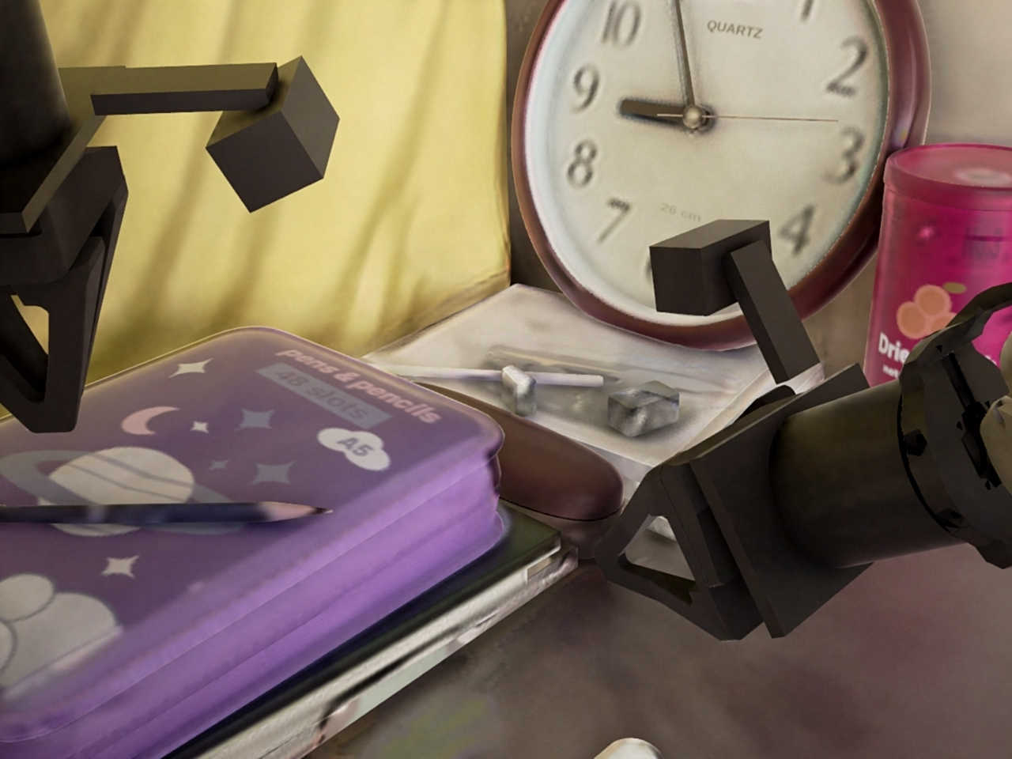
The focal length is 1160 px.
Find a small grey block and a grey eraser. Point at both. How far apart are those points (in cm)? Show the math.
Small grey block: pixel (642, 398), depth ≈ 56.2 cm
Grey eraser: pixel (522, 401), depth ≈ 57.8 cm
Difference in the image plane ≈ 5.8 cm
Depth difference = 57.8 − 56.2 = 1.6 cm
Total distance = √(difference in the image plane² + depth difference²) = √(5.8² + 1.6²) = 6.0 cm
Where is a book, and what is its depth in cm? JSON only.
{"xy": [238, 749], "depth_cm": 38.7}
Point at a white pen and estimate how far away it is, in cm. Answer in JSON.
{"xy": [401, 371], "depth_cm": 62.8}
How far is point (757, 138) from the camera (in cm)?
64.1
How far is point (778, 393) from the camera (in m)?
0.460
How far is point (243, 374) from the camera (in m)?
0.504
